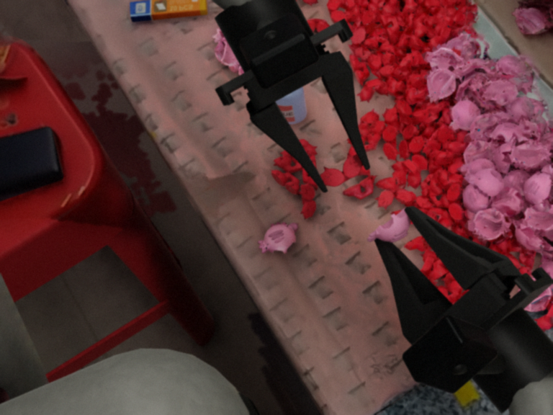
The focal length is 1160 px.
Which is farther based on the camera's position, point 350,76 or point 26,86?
point 26,86

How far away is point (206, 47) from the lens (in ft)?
3.84

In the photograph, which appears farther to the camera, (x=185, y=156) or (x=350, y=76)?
(x=185, y=156)

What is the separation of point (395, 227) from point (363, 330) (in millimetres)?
234

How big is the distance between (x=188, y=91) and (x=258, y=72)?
43.3 cm

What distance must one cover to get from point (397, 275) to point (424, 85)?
0.34 m

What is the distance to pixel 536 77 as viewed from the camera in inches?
43.73

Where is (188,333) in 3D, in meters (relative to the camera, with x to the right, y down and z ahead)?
(-0.133, 0.191, 1.746)

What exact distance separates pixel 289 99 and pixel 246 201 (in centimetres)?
10.3

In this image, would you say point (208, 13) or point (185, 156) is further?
point (208, 13)

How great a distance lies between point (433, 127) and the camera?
1075mm

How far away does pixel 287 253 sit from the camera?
41.24 inches

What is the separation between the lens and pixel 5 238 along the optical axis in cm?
137.6

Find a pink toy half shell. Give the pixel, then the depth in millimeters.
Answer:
(393, 235), 794 millimeters

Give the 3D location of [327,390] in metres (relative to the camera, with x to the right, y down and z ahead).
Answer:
(0.043, 0.155, 0.984)

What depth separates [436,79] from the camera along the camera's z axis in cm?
108.0

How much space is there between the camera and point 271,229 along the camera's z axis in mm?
1048

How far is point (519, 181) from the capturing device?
3.332 ft
